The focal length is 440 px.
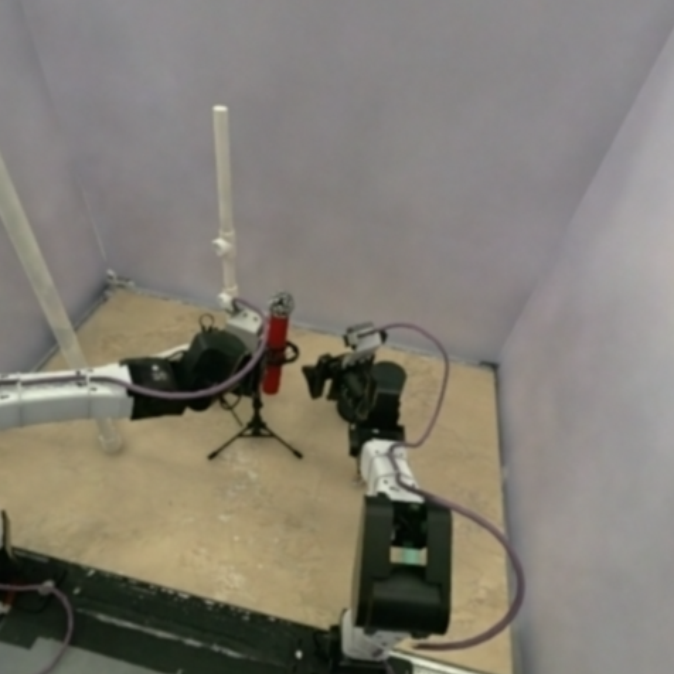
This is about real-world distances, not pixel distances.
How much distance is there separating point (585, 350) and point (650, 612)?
1.335 ft

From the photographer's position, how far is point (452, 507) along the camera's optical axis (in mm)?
398

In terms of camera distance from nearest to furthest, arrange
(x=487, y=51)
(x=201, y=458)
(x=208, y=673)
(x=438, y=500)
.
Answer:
1. (x=438, y=500)
2. (x=208, y=673)
3. (x=487, y=51)
4. (x=201, y=458)

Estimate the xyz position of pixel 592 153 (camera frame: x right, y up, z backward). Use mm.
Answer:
(485, 348, -855)

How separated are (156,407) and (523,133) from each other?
81.0 cm

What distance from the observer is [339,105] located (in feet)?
2.92

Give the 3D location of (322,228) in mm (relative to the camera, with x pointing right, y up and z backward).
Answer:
(-36, 262, -1082)

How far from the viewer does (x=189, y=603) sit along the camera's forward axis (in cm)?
74.7

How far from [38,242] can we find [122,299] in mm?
264

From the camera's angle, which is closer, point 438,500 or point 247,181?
point 438,500

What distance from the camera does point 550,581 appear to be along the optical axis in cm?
74.4

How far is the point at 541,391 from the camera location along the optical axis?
92.3 cm

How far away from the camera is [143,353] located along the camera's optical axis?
1.14 meters

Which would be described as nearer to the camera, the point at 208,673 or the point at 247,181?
the point at 208,673

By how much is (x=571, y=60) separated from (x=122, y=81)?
0.87m

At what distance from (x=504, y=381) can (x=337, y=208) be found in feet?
2.00

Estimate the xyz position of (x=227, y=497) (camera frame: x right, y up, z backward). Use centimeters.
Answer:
(-22.2, -32.5, -89.0)

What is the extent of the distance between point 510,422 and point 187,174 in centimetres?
96.6

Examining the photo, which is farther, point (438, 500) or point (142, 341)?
point (142, 341)

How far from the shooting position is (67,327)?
69.0 centimetres

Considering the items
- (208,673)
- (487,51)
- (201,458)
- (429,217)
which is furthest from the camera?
(429,217)

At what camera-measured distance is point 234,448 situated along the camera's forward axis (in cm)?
97.2

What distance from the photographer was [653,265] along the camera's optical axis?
2.108 ft
